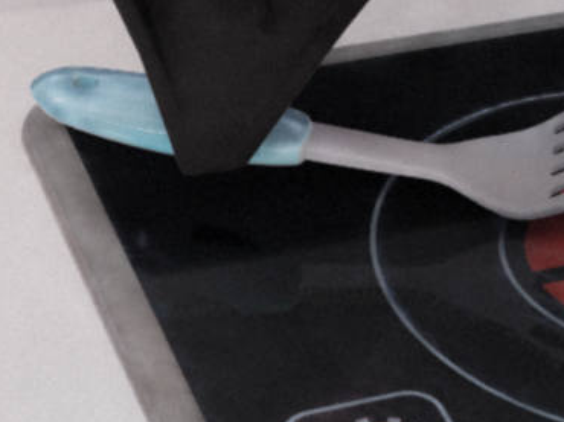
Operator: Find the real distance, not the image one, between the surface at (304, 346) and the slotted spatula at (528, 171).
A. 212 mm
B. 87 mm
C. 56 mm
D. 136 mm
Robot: C. 56 mm
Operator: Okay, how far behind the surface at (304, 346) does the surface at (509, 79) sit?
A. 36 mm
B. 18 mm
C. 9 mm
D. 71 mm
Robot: D. 71 mm
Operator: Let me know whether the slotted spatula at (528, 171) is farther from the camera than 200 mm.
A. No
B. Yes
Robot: B. Yes
